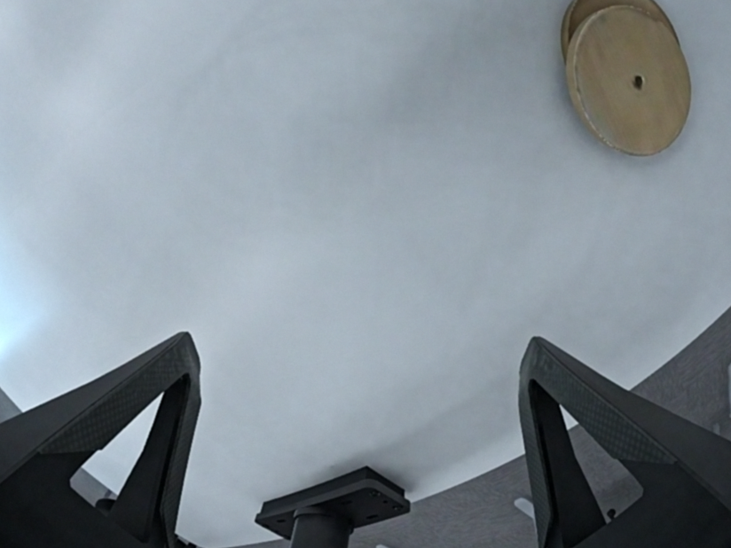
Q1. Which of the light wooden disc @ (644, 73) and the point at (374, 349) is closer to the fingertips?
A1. the point at (374, 349)

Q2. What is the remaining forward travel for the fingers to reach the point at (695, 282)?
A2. 108 mm

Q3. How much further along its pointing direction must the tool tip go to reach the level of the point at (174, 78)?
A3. 161 mm

